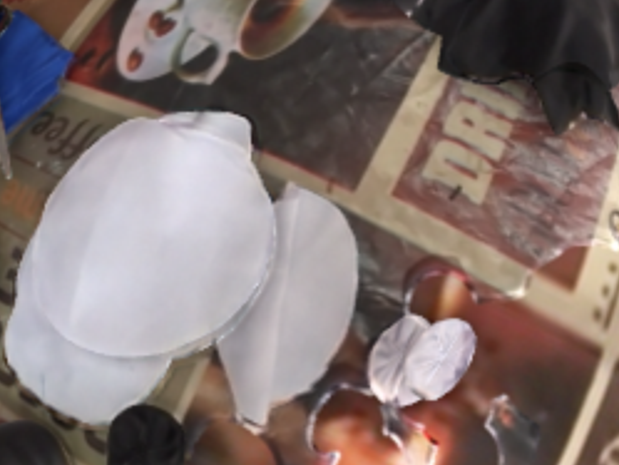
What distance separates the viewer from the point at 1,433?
0.15 metres

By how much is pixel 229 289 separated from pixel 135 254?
0.145 ft

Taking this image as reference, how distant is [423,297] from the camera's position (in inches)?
7.39

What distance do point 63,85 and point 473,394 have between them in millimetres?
255

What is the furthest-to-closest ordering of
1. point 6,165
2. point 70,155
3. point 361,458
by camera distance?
point 70,155, point 6,165, point 361,458

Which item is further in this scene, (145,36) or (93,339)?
(145,36)

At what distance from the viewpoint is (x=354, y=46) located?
0.22m

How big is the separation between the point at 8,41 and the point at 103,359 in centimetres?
20.4

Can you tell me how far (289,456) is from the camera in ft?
0.57

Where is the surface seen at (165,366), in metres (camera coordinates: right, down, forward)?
(-0.061, 0.054, 0.184)

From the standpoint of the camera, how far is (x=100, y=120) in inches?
8.60

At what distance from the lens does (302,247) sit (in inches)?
7.64

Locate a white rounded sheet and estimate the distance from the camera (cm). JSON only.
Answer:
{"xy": [314, 272], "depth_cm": 19.0}

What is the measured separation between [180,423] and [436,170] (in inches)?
6.04

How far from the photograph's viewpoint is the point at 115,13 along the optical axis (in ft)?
0.78

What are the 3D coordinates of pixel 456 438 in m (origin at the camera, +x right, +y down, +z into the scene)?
(0.060, 0.083, 0.172)

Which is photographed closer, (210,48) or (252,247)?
(252,247)

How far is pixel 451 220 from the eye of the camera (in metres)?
0.20
